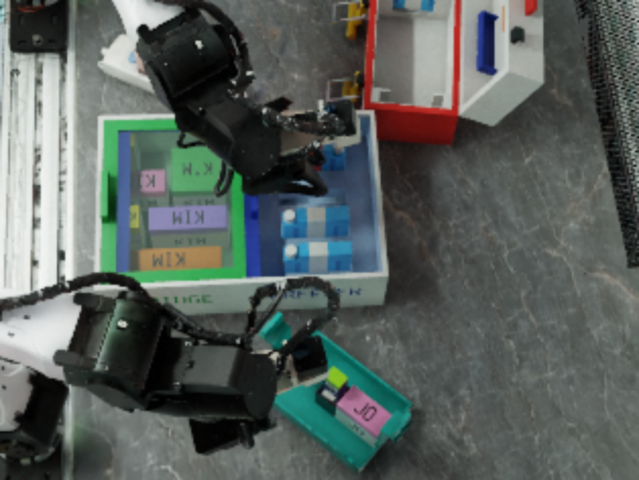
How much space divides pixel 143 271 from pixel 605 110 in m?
0.558

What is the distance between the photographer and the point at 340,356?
4.835 ft

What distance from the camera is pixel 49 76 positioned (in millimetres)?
1640

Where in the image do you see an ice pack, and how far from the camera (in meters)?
(314,222), 1.474 meters

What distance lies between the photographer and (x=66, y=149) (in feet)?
5.267

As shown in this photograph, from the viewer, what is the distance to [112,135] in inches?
58.98

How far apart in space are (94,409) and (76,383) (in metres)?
0.386

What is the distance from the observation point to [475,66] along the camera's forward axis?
5.140 ft

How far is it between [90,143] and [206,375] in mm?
618

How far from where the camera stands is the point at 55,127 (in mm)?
1608

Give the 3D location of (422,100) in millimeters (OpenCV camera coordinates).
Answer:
(137, -187, 1627)

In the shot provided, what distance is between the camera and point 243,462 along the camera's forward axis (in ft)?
4.684

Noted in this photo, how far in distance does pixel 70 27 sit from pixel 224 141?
52.3 centimetres

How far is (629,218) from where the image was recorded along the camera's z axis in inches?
44.89

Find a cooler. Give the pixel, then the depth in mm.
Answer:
(491, 41), 1590 mm

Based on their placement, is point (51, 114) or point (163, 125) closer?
point (163, 125)

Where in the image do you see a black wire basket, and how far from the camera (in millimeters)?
[601, 80], 1206 millimeters

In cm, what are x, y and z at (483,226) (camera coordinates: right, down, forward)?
(21.0, -1.7, 155.9)
